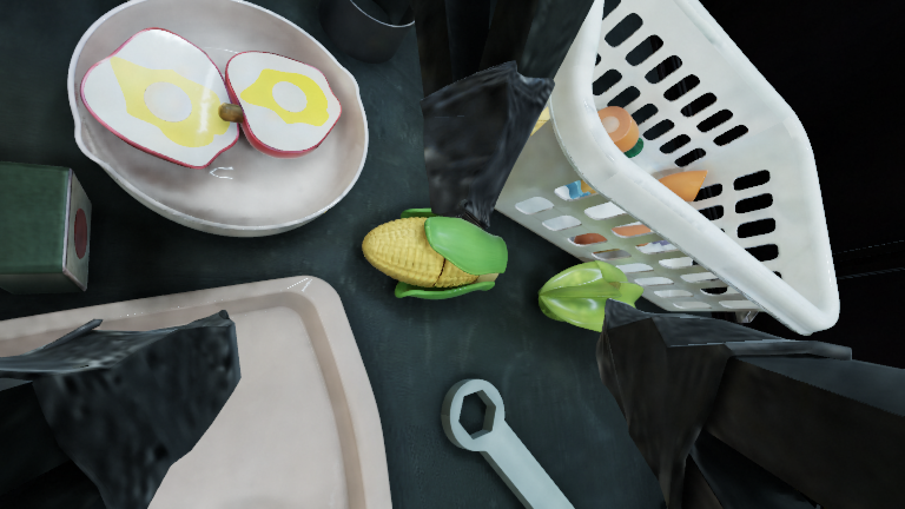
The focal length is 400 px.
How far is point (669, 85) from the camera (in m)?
0.335
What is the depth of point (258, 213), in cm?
19.9
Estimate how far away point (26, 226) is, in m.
0.129
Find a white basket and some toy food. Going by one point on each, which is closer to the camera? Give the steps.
White basket: pixel (542, 182), depth: about 23.1 cm
Toy food: pixel (269, 88), depth: about 19.4 cm
Comparison: 19.4 < 23.1
Answer: toy food
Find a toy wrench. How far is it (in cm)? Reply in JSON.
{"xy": [522, 483], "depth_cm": 23.4}
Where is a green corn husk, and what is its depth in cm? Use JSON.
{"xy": [481, 249], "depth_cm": 22.0}
